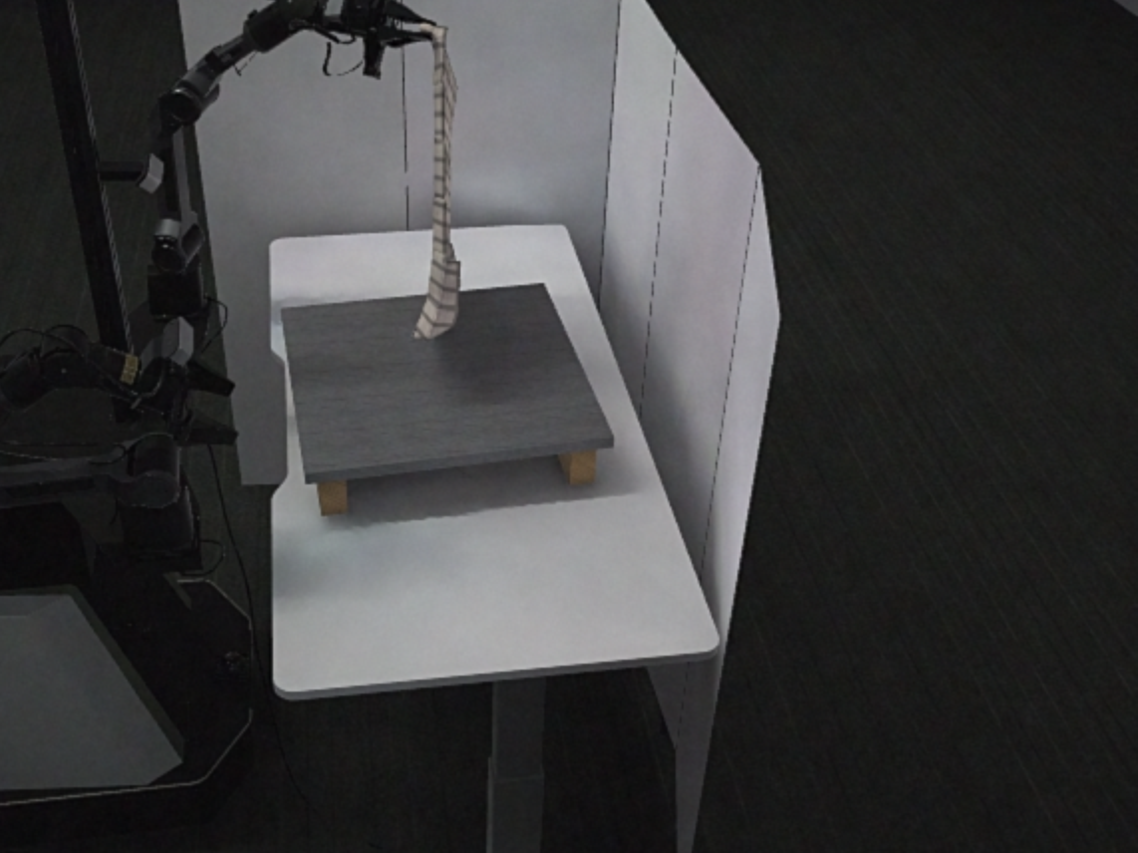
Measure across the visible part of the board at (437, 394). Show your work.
Real size ≈ 46.1 cm
Opposite edges: (295, 412), (585, 376)
Apparent size = √((585 - 295)² + (412 - 376)²) = 292 px
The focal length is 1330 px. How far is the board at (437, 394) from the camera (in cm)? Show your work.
Distance = focal length · real size / apparent size = 1330 · 46.1 / 292 = 210.0 cm
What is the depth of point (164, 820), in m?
2.342
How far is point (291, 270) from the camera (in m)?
2.570
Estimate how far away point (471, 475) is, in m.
2.077
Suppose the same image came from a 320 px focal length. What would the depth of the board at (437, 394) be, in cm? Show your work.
Distance = focal length · real size / apparent size = 320 · 46.1 / 292 = 50.5 cm
